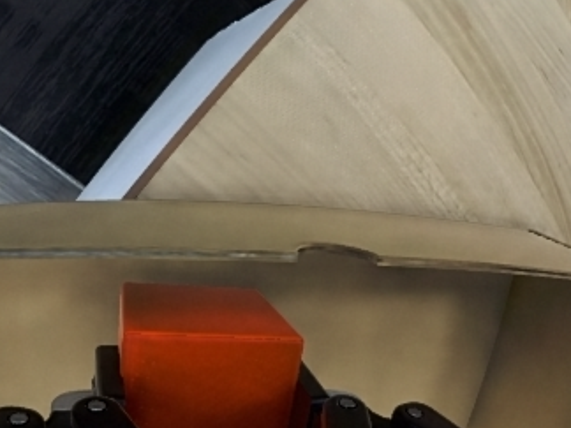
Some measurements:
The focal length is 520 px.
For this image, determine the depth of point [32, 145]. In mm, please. 964
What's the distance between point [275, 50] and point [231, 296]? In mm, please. 104
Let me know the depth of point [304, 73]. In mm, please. 216
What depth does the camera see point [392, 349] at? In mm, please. 257
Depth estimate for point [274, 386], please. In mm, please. 142
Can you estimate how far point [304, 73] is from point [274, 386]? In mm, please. 131
